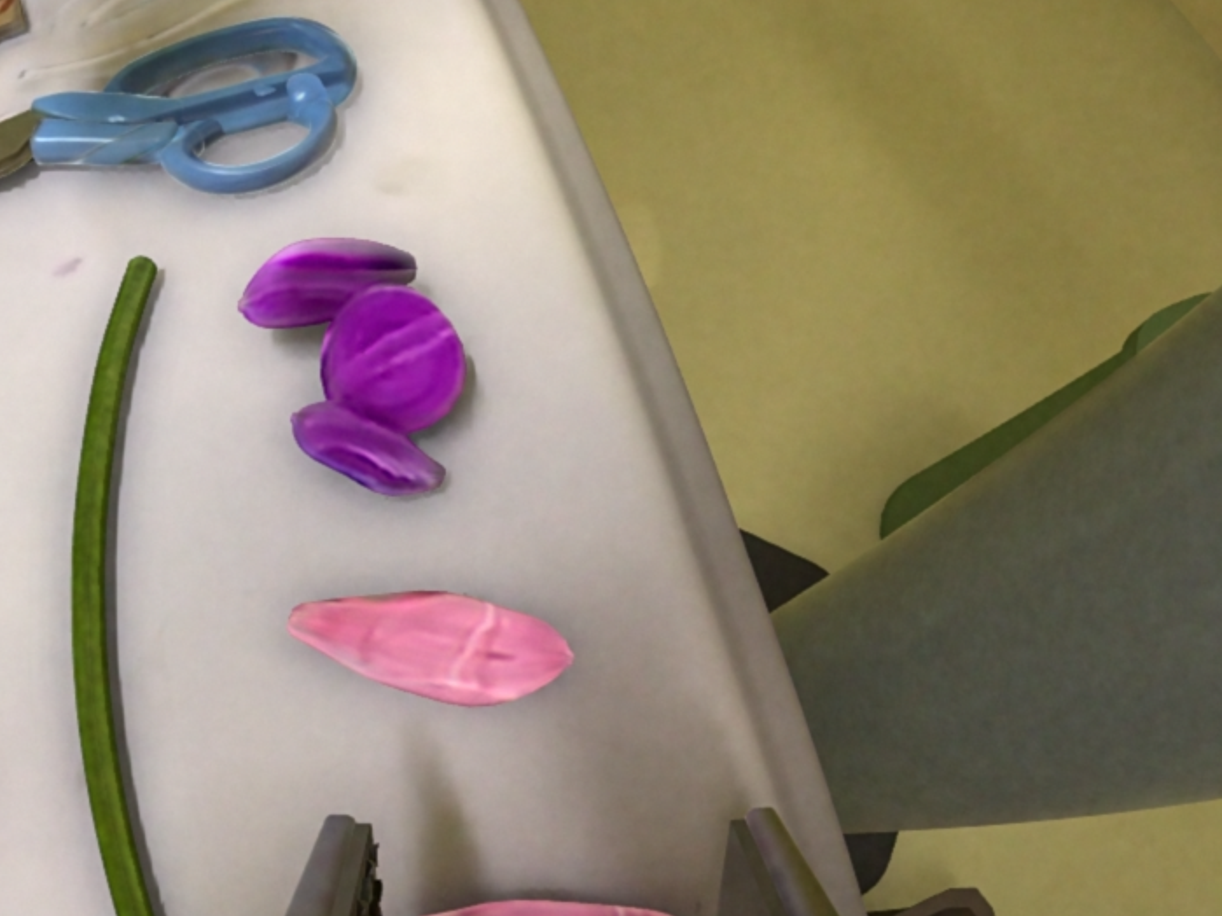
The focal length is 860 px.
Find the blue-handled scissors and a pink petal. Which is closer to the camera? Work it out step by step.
Blue-handled scissors: pixel (112, 116), depth ≈ 19.4 cm
Pink petal: pixel (476, 656), depth ≈ 16.3 cm
Comparison: 16.3 < 19.4
Answer: pink petal
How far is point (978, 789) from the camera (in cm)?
32.6
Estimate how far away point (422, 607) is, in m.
0.163
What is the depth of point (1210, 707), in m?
0.192
